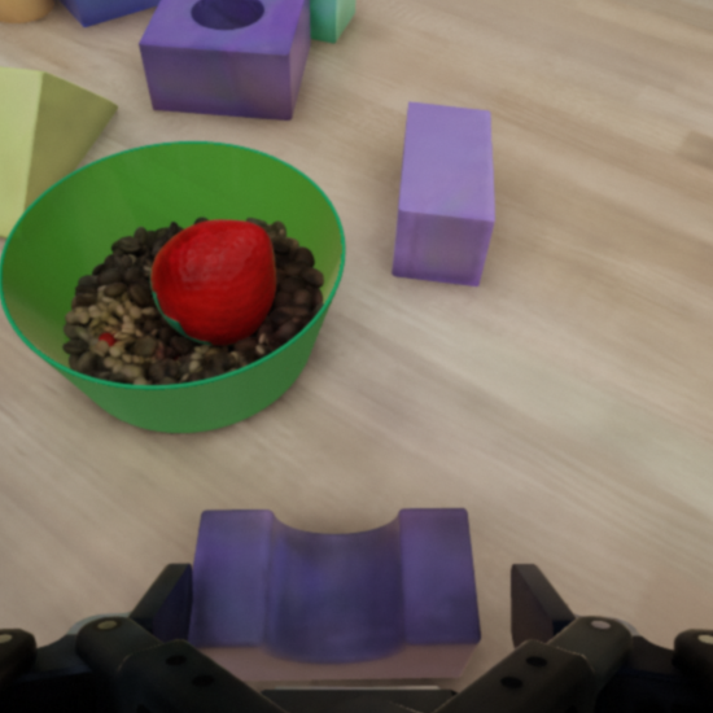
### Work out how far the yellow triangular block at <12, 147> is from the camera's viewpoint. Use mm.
~310 millimetres.

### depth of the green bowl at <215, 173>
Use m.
~0.293 metres.

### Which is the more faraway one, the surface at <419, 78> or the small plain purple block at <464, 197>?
The surface at <419, 78>.

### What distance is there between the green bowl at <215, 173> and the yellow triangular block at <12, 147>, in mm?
~96 millimetres.

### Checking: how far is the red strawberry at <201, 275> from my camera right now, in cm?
~24.4 centimetres.

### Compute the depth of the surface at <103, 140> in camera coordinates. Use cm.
~36.3 centimetres.

